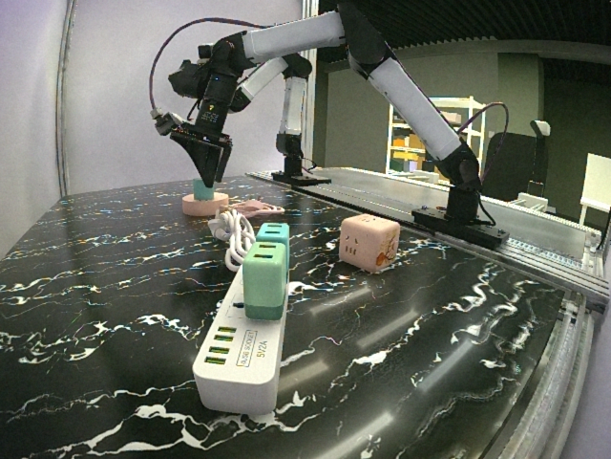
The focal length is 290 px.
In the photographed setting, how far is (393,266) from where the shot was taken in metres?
0.37

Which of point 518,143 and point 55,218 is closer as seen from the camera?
point 55,218

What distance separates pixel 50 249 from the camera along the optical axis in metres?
0.35

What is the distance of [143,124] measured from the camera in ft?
3.05

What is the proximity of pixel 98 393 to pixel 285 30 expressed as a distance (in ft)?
1.83

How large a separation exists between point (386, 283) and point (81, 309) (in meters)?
0.33

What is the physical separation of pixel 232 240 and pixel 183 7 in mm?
1108

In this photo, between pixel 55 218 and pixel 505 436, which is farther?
pixel 55 218

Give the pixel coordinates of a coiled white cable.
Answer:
(218, 230)

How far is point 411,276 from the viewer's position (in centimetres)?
33.7

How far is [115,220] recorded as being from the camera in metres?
0.51

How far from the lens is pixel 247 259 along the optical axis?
7.25 inches

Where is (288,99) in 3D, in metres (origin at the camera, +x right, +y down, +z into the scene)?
(-0.054, -0.419, 0.874)

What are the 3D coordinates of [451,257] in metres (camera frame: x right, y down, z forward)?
(0.219, 0.042, 0.397)

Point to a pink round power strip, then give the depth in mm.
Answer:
(220, 200), 565 mm

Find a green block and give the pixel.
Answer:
(272,274)

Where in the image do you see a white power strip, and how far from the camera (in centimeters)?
(225, 370), 14.7 centimeters

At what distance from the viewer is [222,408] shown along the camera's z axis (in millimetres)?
147

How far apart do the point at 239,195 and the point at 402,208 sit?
0.42 meters

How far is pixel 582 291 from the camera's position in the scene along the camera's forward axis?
282mm

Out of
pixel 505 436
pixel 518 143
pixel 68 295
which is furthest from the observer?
pixel 518 143
